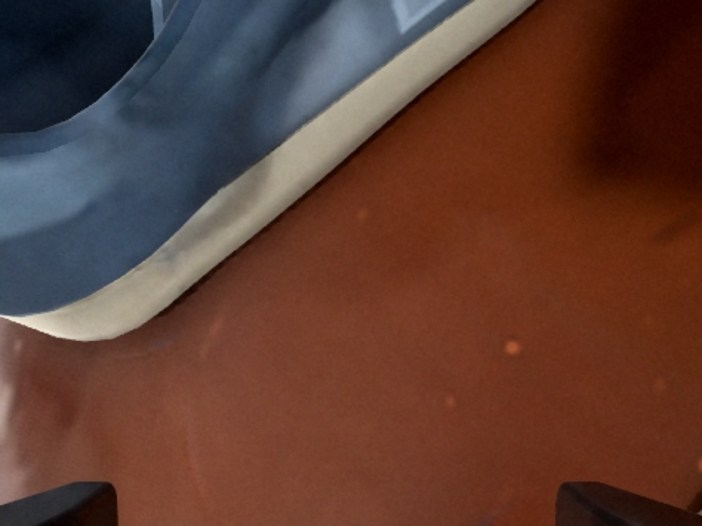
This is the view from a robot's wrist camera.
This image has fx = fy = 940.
- How much distance separates the camera from pixel <221, 260>?
A: 44.8 cm
B: 25.8 cm
C: 78.0 cm
D: 14.8 cm
- B
- Relative to the camera, is pixel <51, 280> farther off than pixel <553, 126>?
A: No
B: Yes
- A
- Give me the depth of pixel <251, 24>.
A: 59.5 cm
B: 19.6 cm
C: 34.1 cm
D: 103.7 cm
- B
- If I'm looking through this camera, how far away is pixel <139, 240>?
A: 20.9 cm
B: 30.2 cm
- A
- Estimate depth: pixel <298, 94>.
A: 11.7 cm
B: 22.9 cm
- B
- Under 10 cm from the camera, pixel <508, 120>?
A: No
B: Yes
- A
